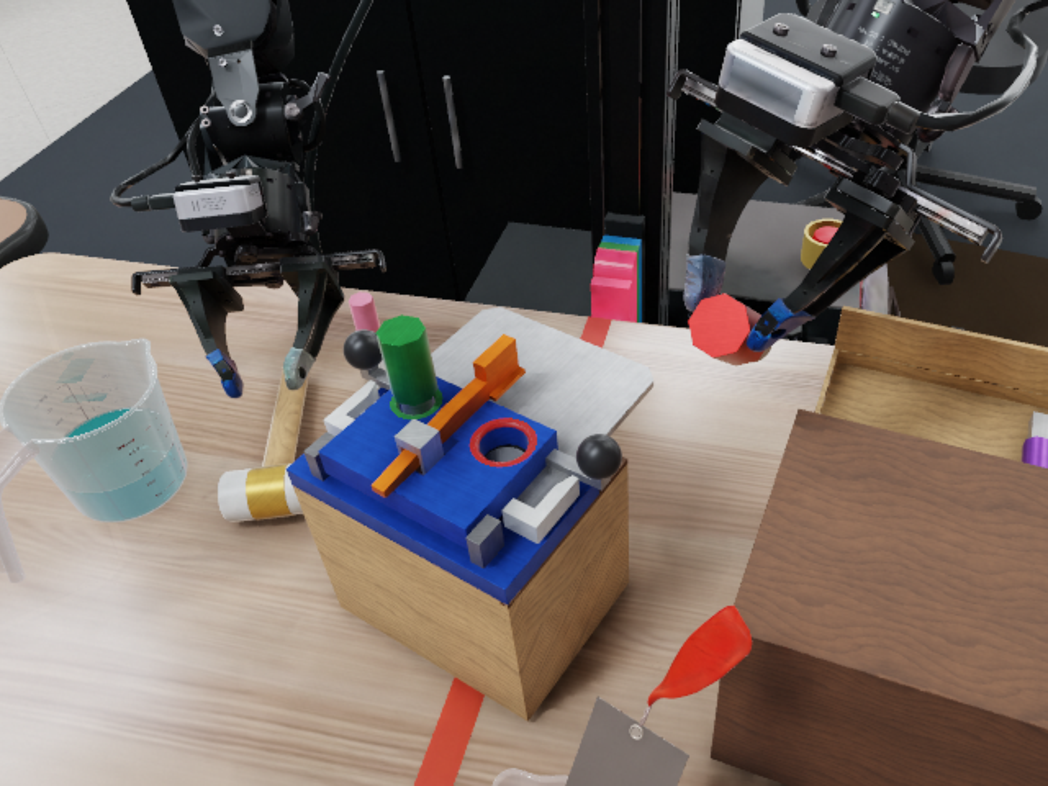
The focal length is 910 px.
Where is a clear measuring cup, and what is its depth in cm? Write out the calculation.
Pixel: (74, 411)
Endpoints: (25, 370), (105, 522)
Apparent size = √((105 - 25)² + (522 - 370)²) = 172 px
Physical size ≈ 10.8 cm
Distance from the camera = focal length · physical size / apparent size = 910 · 10.8 / 172 = 57.1 cm
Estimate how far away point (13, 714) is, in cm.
50.4
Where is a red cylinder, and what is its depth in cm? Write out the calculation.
Pixel: (724, 325)
Endpoints: (715, 358), (747, 306)
Apparent size = √((747 - 715)² + (358 - 306)²) = 61 px
Physical size ≈ 2.7 cm
Distance from the camera = focal length · physical size / apparent size = 910 · 2.7 / 61 = 40.3 cm
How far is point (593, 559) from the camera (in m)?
0.49
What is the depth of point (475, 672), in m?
0.49
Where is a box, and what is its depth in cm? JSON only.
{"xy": [408, 580], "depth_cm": 46.5}
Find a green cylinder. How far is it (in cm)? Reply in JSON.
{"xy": [400, 343], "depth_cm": 42.9}
